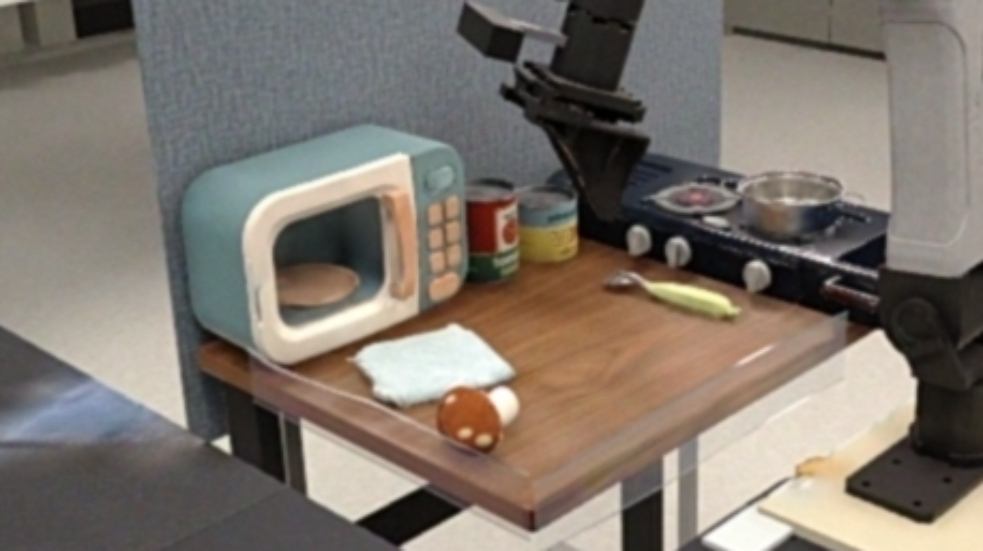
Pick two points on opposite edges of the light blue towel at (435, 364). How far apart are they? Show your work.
Physical size ≈ 10.6 cm
Edges: (371, 380), (493, 350)
Apparent size = √((493 − 371)² + (380 − 350)²) = 126 px
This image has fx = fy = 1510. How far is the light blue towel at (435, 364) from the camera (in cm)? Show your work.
Distance from the camera = focal length × physical size ÷ apparent size = 1510 × 10.6 ÷ 126 = 127.0 cm
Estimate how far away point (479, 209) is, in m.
1.38
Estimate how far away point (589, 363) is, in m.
1.25
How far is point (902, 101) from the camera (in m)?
1.01
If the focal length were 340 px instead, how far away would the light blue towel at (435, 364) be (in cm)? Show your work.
Distance from the camera = focal length × physical size ÷ apparent size = 340 × 10.6 ÷ 126 = 28.6 cm
